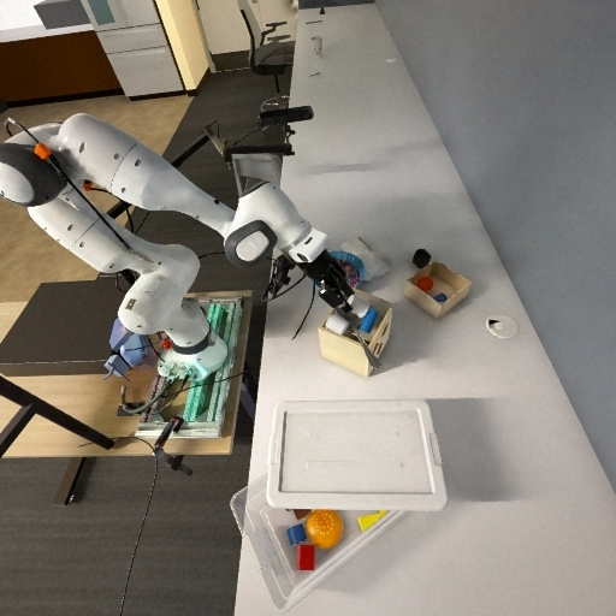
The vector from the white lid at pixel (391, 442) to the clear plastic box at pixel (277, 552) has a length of 322 mm.
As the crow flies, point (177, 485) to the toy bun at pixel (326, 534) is 1403 mm.
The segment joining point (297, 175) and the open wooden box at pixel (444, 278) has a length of 857 mm.
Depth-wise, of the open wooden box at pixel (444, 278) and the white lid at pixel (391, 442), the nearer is the white lid.
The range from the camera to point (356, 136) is 1707 mm.
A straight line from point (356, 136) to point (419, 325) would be 1180 mm long.
